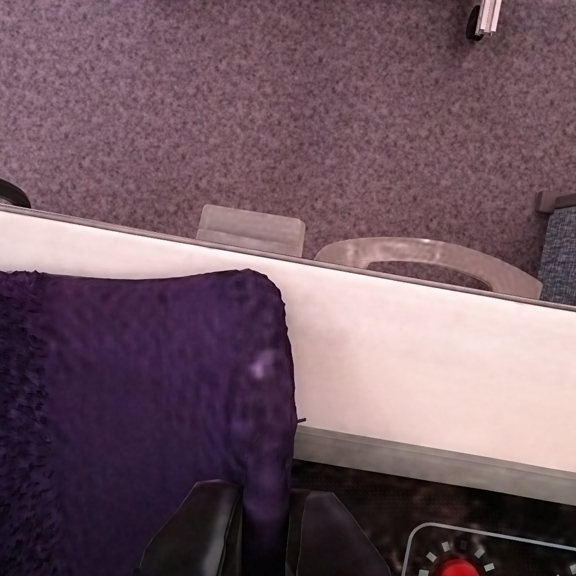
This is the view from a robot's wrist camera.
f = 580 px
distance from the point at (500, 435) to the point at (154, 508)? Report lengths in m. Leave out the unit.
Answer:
0.096
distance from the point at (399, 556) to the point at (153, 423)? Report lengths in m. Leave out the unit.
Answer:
0.077
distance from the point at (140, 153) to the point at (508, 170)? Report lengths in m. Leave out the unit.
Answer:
0.501
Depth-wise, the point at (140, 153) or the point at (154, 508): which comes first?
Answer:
point at (154, 508)
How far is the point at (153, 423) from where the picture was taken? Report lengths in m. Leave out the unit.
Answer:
0.148
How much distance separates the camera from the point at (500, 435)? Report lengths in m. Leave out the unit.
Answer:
0.164
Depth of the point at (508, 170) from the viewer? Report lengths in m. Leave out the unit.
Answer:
0.797
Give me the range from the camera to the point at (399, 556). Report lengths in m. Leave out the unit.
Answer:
0.161
